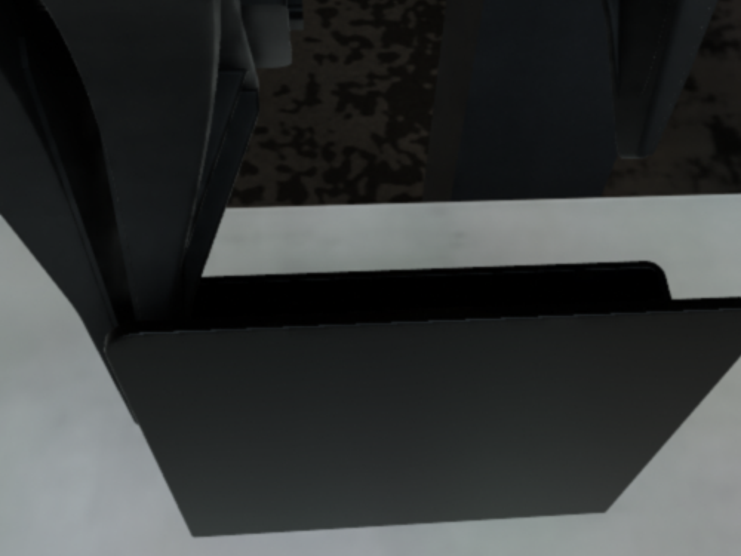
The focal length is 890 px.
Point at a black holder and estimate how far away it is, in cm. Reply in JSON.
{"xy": [354, 414], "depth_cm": 19.2}
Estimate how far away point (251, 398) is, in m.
0.180
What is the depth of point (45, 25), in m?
0.149
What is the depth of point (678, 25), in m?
0.150
